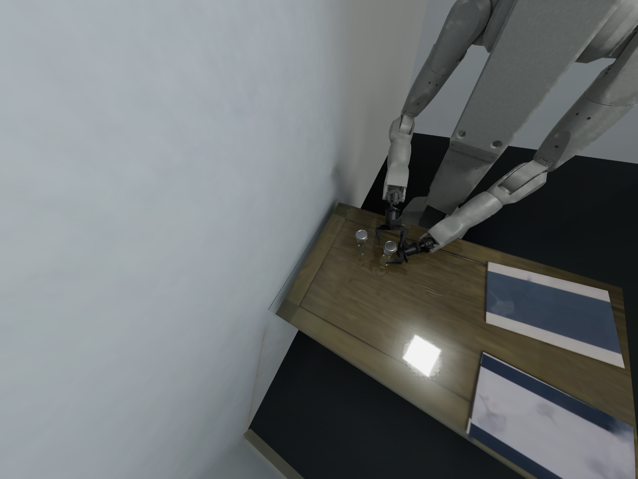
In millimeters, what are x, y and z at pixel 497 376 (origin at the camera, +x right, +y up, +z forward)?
(703, -542, 742)

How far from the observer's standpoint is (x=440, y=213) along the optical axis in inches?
45.79

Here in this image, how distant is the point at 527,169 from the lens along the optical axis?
2.358 feet

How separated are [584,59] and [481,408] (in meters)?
1.129

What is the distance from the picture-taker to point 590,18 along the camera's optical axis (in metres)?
0.405

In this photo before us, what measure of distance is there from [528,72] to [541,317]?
0.923 m

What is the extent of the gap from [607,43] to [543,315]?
0.912 metres

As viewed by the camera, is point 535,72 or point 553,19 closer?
point 553,19

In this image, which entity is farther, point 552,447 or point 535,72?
point 552,447

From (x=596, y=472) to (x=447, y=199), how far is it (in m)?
1.073

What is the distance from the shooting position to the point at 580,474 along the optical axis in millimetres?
603

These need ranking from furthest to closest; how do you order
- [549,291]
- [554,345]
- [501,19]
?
[549,291] > [554,345] > [501,19]

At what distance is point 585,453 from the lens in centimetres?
62.0

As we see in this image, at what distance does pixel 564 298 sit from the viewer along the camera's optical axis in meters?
0.822

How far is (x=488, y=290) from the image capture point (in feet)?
2.899

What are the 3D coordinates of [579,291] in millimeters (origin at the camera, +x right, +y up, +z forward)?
(1144, -226, 824)

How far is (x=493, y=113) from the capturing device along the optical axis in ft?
2.025

